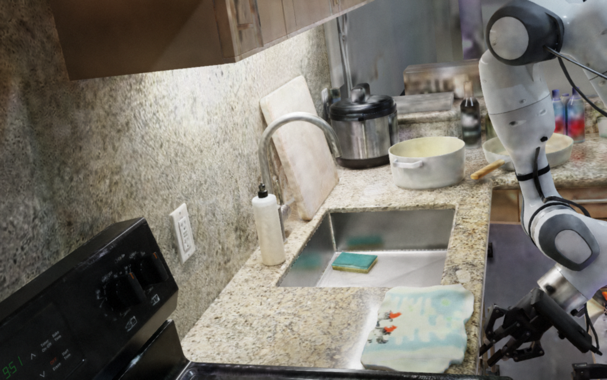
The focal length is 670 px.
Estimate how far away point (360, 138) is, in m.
2.356
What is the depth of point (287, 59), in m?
2.140
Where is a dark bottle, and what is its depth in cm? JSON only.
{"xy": [468, 112], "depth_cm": 239.0}
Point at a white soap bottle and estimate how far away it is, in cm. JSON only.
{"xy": [272, 222], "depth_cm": 166.5}
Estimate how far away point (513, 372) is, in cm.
219.5
